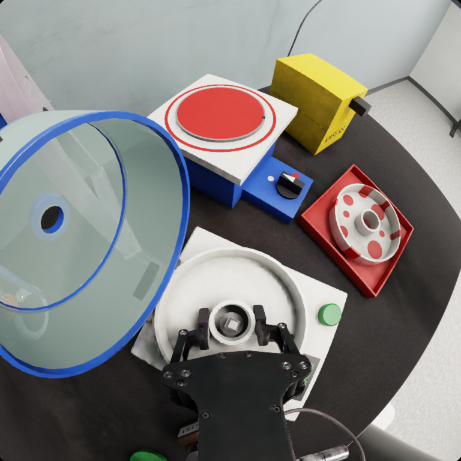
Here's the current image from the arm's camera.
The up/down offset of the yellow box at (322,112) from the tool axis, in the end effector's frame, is 0.20m up.
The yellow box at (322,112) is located 0.30m from the end effector's fingertips.
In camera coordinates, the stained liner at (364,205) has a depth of 0.31m.
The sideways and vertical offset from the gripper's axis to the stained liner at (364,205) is 0.22m right and 0.06m up.
